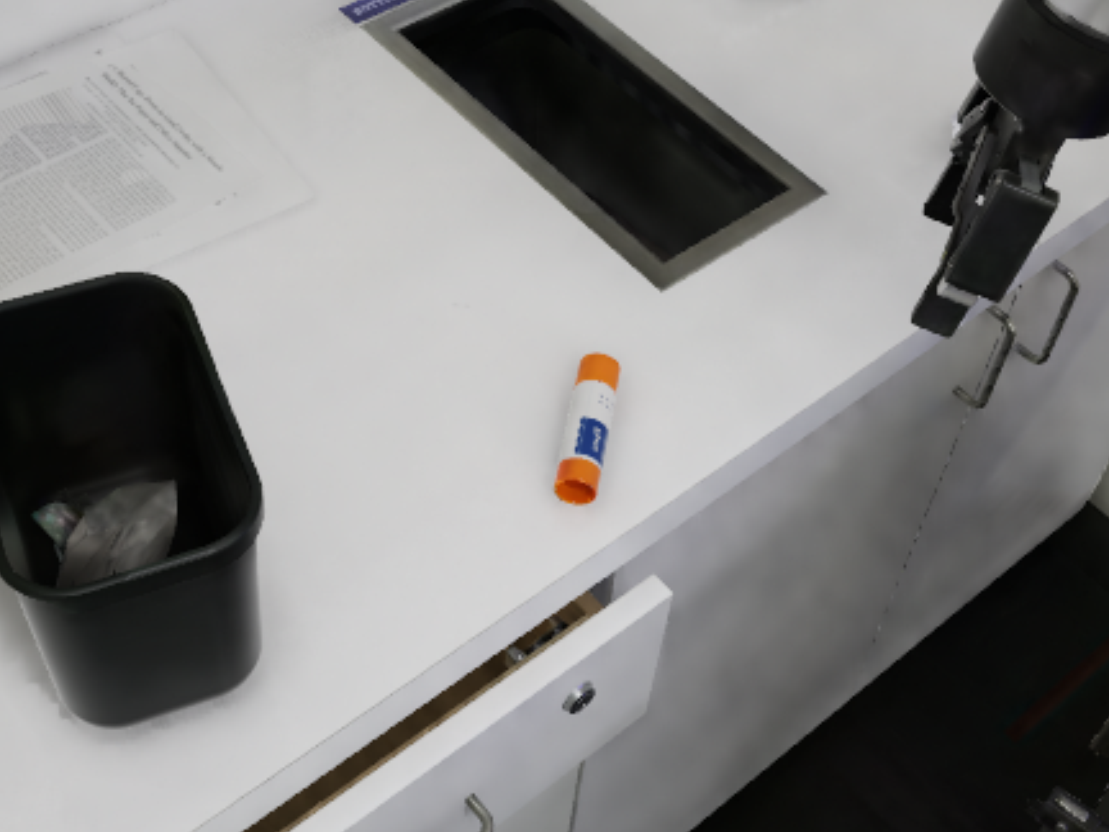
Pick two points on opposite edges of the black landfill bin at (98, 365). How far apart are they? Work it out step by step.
Physical size ≈ 23.2 cm
Opposite edges: (32, 292), (172, 713)
Size in pixels = √((172 − 32)² + (713 − 292)²) = 444 px
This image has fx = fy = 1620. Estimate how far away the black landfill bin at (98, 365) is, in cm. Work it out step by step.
Depth = focal length × physical size / size in pixels = 1620 × 23.2 / 444 = 84.6 cm
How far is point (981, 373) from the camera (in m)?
1.354
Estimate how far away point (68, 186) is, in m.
1.131
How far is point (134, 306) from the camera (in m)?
0.875
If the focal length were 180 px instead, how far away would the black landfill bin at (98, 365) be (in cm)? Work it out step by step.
Depth = focal length × physical size / size in pixels = 180 × 23.2 / 444 = 9.4 cm
